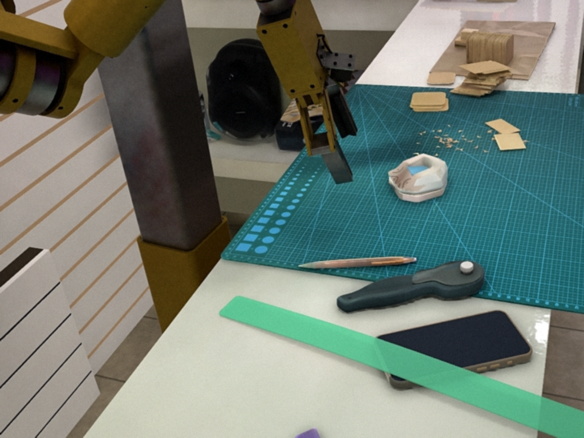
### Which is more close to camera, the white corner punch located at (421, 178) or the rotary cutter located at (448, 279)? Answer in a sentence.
The closer one is the rotary cutter.

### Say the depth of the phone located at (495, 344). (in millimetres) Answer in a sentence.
The phone located at (495, 344) sits about 695 mm away.

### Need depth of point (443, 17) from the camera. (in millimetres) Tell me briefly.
Maybe 1662 mm.

